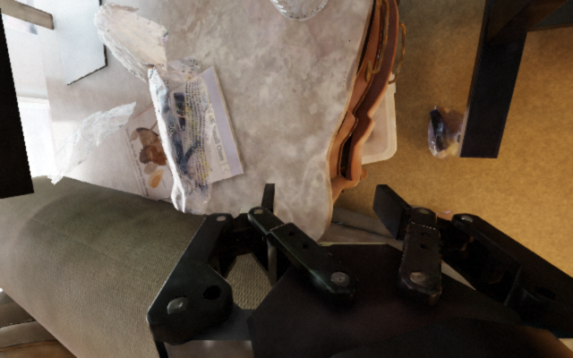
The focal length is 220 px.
For the fingertips to be even with the crumpled clear plastic packaging seen at x=192, y=145, the arm must advance 13.6 centimeters.
The along-axis distance from the fingertips to the plastic wrap seen at x=138, y=34 works out to 17.1 centimeters.
With respect to the gripper tips, the lateral displacement of the plastic wrap seen at x=138, y=34 is 21.0 centimeters to the left.
